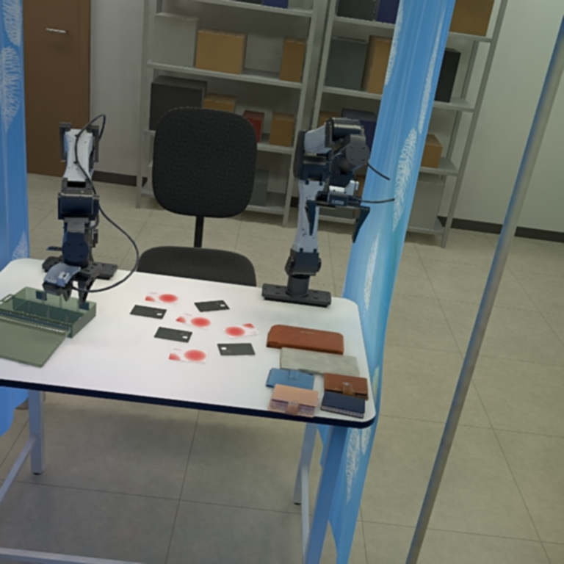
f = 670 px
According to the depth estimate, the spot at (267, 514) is 7.1 feet from the camera.
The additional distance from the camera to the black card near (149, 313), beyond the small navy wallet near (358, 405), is 0.9 feet.
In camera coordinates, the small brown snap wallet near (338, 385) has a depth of 5.0 feet.
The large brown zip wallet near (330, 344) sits 5.5 feet from the camera.
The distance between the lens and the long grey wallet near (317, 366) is 5.2 feet.
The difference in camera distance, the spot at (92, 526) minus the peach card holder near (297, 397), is 1.9 feet.
